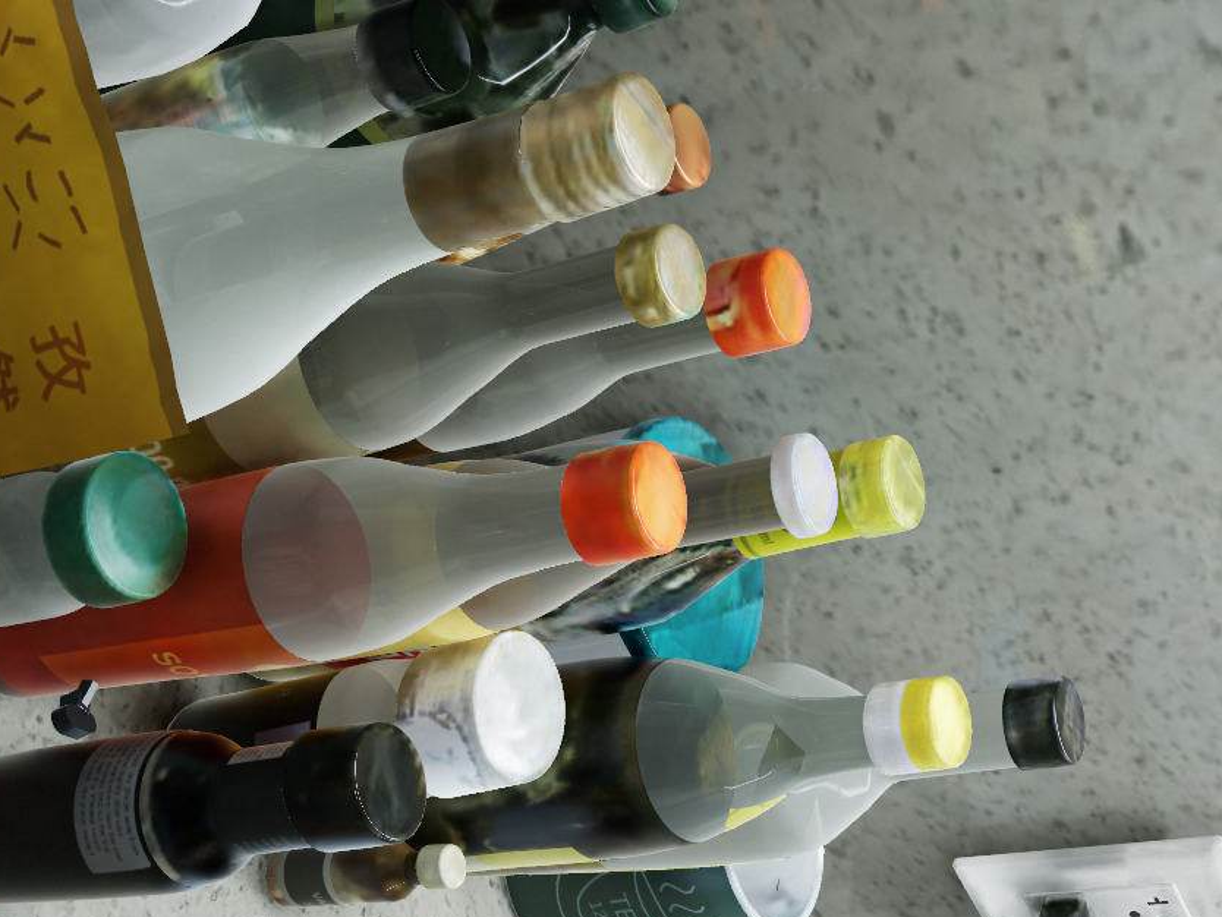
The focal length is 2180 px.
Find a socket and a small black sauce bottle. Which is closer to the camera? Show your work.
Socket: pixel (1149, 904), depth ≈ 90.0 cm
Small black sauce bottle: pixel (110, 844), depth ≈ 62.7 cm
Compare the depths: 62.7 < 90.0
Closer: small black sauce bottle
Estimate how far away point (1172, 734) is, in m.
0.853
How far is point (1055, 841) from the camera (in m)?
0.917
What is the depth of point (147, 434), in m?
0.549
